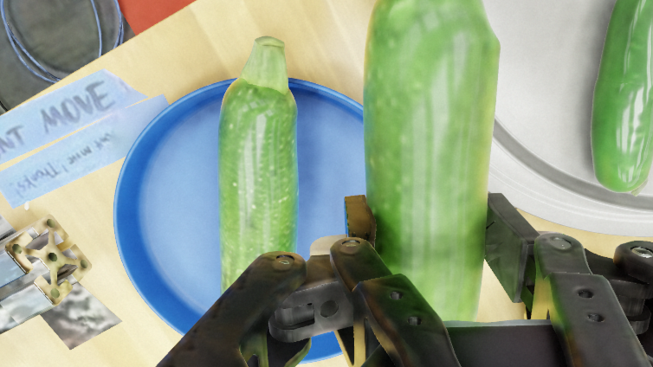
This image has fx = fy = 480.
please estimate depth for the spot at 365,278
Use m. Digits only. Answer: 0.113
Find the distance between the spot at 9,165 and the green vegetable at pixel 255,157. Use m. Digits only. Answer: 0.174
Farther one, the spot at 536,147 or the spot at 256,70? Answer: spot at 536,147
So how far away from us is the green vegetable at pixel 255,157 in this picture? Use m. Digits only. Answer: 0.226
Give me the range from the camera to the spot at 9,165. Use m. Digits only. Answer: 0.291
